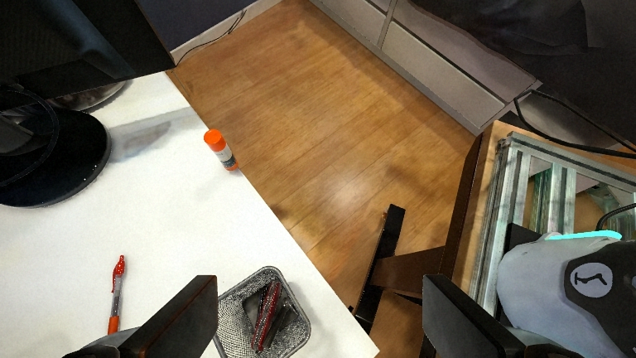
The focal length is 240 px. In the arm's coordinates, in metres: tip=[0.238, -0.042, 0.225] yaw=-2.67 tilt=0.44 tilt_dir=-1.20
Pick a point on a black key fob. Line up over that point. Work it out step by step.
Black key fob: at (282, 313)
Going straight down, the gripper lands at: (309, 277)
Gap right in the picture ≈ -0.037 m
Gap up in the picture ≈ -0.047 m
Picture right, in the arm's axes = (cos(yaw), sin(yaw)) = (cos(-2.67), sin(-2.67)) = (-0.891, -0.454)
Picture up, in the arm's axes = (-sin(yaw), cos(yaw)) = (0.454, -0.891)
Move = gap right × picture right + gap up × picture up = -0.037 × (-0.891, -0.454) + (-0.047) × (0.454, -0.891) = (0.012, 0.059) m
Target = tip + move = (0.238, -0.042) + (0.012, 0.059) = (0.250, 0.017) m
Distance to move = √(0.012² + 0.059²) = 0.060 m
Lined up before moving (within 0.02 m)? 0.060 ≥ 0.02, so no
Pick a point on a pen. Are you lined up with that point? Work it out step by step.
Pen: at (115, 291)
Going straight down, the gripper lands at: (309, 277)
Gap right in the picture ≈ -0.296 m
Gap up in the picture ≈ -0.019 m
Picture right, in the arm's axes = (cos(yaw), sin(yaw)) = (cos(-2.67), sin(-2.67)) = (-0.891, -0.454)
Picture up, in the arm's axes = (-sin(yaw), cos(yaw)) = (0.454, -0.891)
Move = gap right × picture right + gap up × picture up = -0.296 × (-0.891, -0.454) + (-0.019) × (0.454, -0.891) = (0.255, 0.151) m
Target = tip + move = (0.238, -0.042) + (0.255, 0.151) = (0.493, 0.109) m
Distance to move = √(0.255² + 0.151²) = 0.296 m
Lined up (within 0.02 m)? 0.296 ≥ 0.02, so no
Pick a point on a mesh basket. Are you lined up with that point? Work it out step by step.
Mesh basket: at (251, 309)
Going straight down, the gripper lands at: (309, 277)
Gap right in the picture ≈ -0.088 m
Gap up in the picture ≈ -0.046 m
Picture right, in the arm's axes = (cos(yaw), sin(yaw)) = (cos(-2.67), sin(-2.67)) = (-0.891, -0.454)
Picture up, in the arm's axes = (-sin(yaw), cos(yaw)) = (0.454, -0.891)
Move = gap right × picture right + gap up × picture up = -0.088 × (-0.891, -0.454) + (-0.046) × (0.454, -0.891) = (0.058, 0.081) m
Target = tip + move = (0.238, -0.042) + (0.058, 0.081) = (0.296, 0.039) m
Distance to move = √(0.058² + 0.081²) = 0.100 m
Lined up (within 0.02 m)? 0.100 ≥ 0.02, so no
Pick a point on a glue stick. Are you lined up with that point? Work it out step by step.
Glue stick: at (223, 157)
Going straight down, the gripper lands at: (309, 277)
Gap right in the picture ≈ -0.149 m
Gap up in the picture ≈ 0.189 m
Picture right, in the arm's axes = (cos(yaw), sin(yaw)) = (cos(-2.67), sin(-2.67)) = (-0.891, -0.454)
Picture up, in the arm's axes = (-sin(yaw), cos(yaw)) = (0.454, -0.891)
Move = gap right × picture right + gap up × picture up = -0.149 × (-0.891, -0.454) + 0.189 × (0.454, -0.891) = (0.219, -0.101) m
Target = tip + move = (0.238, -0.042) + (0.219, -0.101) = (0.457, -0.143) m
Distance to move = √(0.219² + (-0.101)²) = 0.241 m
Lined up (within 0.02 m)? 0.241 ≥ 0.02, so no
